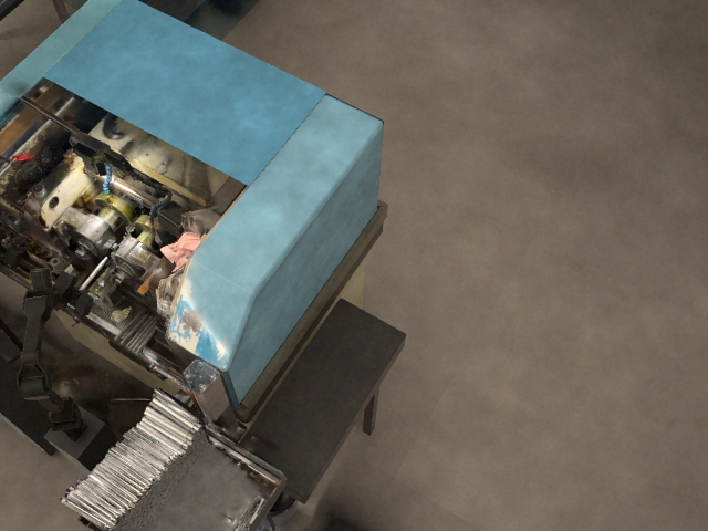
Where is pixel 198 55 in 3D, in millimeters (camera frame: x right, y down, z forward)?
(-510, -687, 2586)

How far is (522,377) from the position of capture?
3.57m

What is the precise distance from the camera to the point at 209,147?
94.69 inches

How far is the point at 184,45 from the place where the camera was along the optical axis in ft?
8.55

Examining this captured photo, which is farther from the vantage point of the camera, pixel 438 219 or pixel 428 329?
pixel 438 219

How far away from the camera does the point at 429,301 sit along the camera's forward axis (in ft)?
12.31

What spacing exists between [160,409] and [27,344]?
432mm

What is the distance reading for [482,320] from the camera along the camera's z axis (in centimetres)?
370.8

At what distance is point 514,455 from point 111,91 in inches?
86.50

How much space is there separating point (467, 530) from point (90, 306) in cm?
178.4

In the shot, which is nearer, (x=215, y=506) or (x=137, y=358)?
(x=215, y=506)

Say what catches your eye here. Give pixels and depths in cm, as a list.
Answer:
- machine component (129, 263): 257.3 cm
- metal tray stand (210, 477): 253.2 cm

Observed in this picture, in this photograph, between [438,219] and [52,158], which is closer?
[52,158]

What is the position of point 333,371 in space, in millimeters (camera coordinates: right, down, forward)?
(-73, 376, 2807)

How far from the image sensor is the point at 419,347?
3.63 m

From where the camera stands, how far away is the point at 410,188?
4.06 metres

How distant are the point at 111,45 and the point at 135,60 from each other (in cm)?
10.8

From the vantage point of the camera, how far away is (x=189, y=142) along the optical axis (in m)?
2.41
